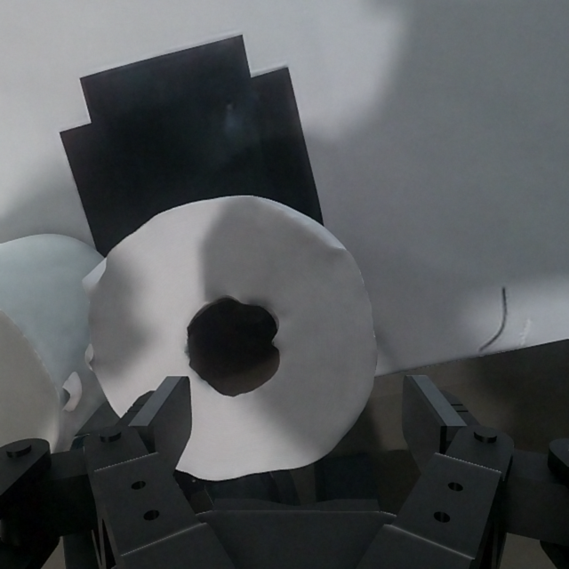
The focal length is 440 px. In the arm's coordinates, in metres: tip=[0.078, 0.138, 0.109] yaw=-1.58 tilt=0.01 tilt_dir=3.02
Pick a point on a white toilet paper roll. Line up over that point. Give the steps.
White toilet paper roll: at (143, 301)
Spot straight below the gripper: (295, 354)
Gap right in the picture ~ -0.067 m
Gap up in the picture ~ 0.024 m
Picture right, in the arm's axes = (cos(yaw), sin(yaw)) = (cos(-1.58), sin(-1.58)) = (-0.009, -1.000)
Picture up, in the arm's axes = (-sin(yaw), cos(yaw)) = (1.000, -0.009)
Move = gap right * picture right + gap up * picture up = -0.067 * (-0.009, -1.000) + 0.024 * (1.000, -0.009) = (0.025, 0.067) m
Target = tip + move = (0.078, 0.138) + (0.025, 0.067) = (0.103, 0.205) m
Distance to move = sqrt(0.025**2 + 0.067**2) = 0.072 m
Lined up before moving (within 0.02 m)? 0.072 >= 0.02, so no
